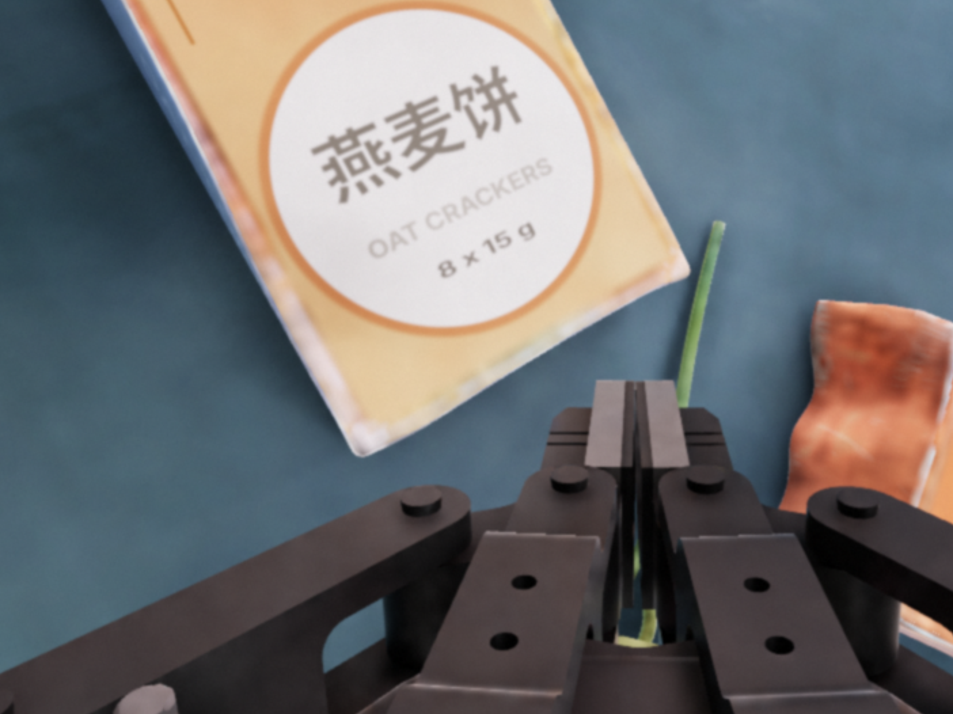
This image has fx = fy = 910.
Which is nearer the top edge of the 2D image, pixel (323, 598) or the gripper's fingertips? The gripper's fingertips are closer to the top edge than pixel (323, 598).
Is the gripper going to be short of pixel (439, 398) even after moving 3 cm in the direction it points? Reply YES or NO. YES
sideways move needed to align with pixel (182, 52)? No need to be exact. Roughly 0.10 m to the left for pixel (182, 52).
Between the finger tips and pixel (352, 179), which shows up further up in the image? In the image, pixel (352, 179) appears further up.
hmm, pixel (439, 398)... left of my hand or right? Looks like left.
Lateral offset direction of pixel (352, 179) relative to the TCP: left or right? From what I can see, left.
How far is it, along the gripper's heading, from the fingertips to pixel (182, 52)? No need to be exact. That'd be 0.06 m.
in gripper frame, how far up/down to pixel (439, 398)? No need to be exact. Go 0.01 m down.
